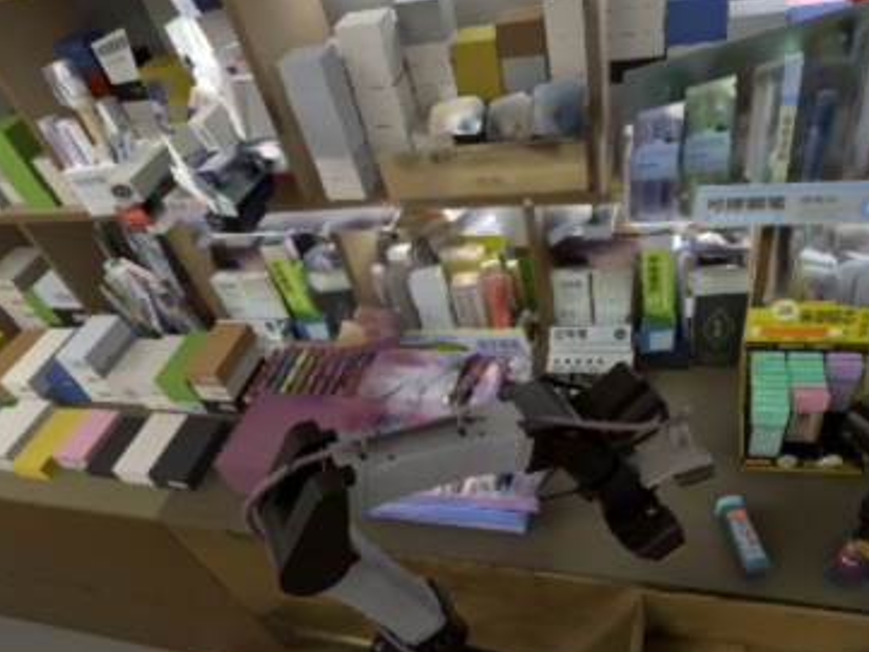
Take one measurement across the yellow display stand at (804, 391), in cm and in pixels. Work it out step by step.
Physical size ≈ 24.7 cm
Edges: (799, 473), (810, 300)
Size in pixels = √((810 - 799)² + (473 - 300)²) = 173 px
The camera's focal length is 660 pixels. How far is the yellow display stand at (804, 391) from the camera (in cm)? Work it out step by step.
Distance from the camera = focal length × physical size / size in pixels = 660 × 24.7 / 173 = 94.2 cm
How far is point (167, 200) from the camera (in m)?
1.055
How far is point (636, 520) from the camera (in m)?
0.705
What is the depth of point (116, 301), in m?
1.369
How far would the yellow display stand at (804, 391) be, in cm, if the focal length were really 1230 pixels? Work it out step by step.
Distance from the camera = focal length × physical size / size in pixels = 1230 × 24.7 / 173 = 175.6 cm
